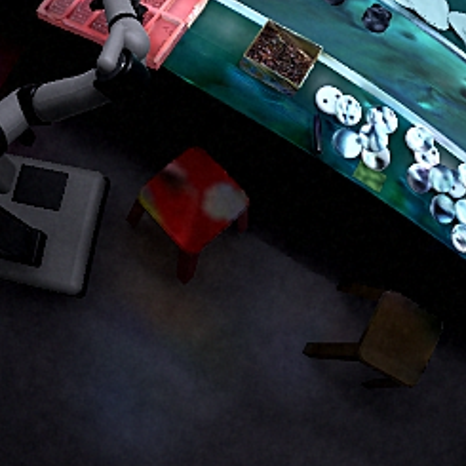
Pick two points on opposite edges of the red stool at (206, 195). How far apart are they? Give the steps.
Real span ≈ 28.0 cm
Edges: (165, 233), (229, 175)
Span in pixels = √((229 − 165)² + (233 − 175)²) = 86 px
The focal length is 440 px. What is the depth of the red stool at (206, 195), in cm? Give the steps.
Depth = focal length × real span ÷ span in pixels = 440 × 28.0 ÷ 86 = 143.3 cm
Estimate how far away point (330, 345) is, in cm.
160.7
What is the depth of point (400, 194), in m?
1.163
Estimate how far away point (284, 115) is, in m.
1.137
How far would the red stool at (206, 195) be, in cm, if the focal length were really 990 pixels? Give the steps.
Depth = focal length × real span ÷ span in pixels = 990 × 28.0 ÷ 86 = 322.3 cm
